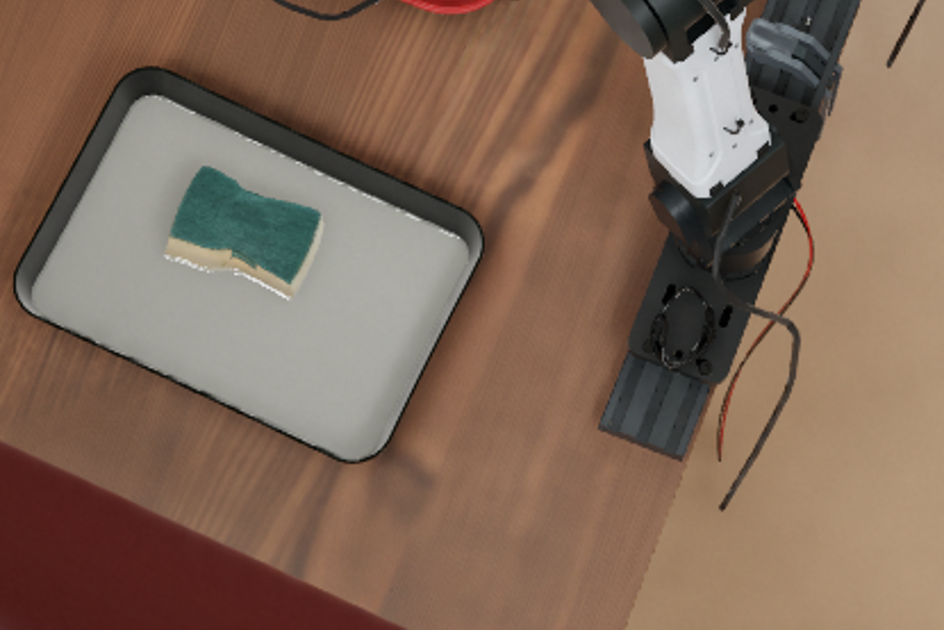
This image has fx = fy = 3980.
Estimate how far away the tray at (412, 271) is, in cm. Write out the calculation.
Physical span ≈ 26.7 cm
Edges: (66, 176), (434, 350)
Apparent span = √((434 − 66)² + (350 − 176)²) = 407 px
Depth = focal length × physical span / apparent span = 3980 × 26.7 / 407 = 261.1 cm
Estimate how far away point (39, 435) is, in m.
2.584
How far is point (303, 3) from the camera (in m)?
2.701
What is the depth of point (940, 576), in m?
3.398
